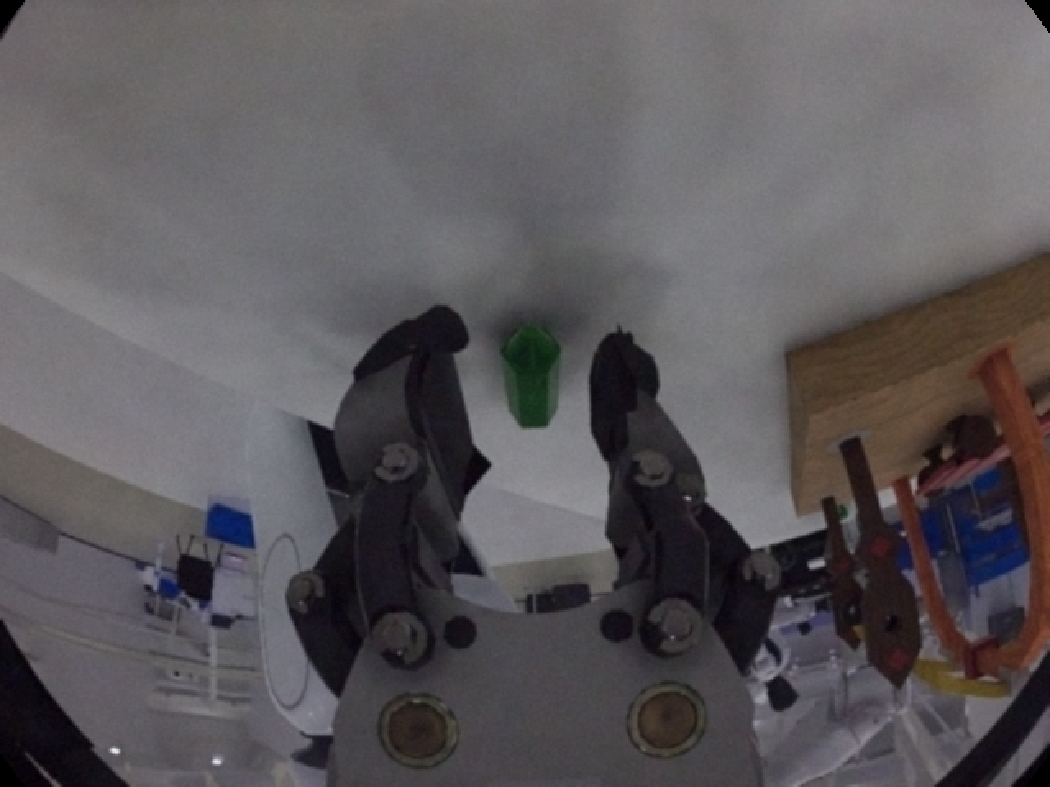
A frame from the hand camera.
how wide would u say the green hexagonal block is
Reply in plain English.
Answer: About 17 millimetres, judging by the image.
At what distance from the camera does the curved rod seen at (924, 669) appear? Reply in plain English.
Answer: About 108 millimetres.
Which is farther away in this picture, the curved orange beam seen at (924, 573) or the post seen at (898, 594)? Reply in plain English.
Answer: I'd go with the curved orange beam.
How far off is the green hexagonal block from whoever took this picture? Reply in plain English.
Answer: Estimated at 132 millimetres.
